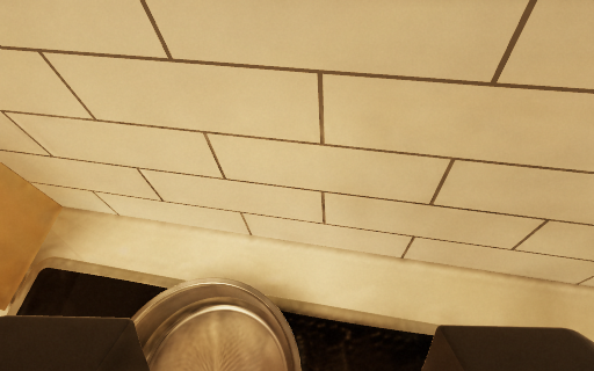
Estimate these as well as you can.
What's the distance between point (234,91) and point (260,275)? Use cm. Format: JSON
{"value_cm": 13.9}

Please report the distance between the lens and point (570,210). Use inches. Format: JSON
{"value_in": 6.0}

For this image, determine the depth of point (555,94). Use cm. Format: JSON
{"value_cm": 10.4}

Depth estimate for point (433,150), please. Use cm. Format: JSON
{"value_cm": 13.5}

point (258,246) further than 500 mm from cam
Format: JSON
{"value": false}

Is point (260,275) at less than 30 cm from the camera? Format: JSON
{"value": true}

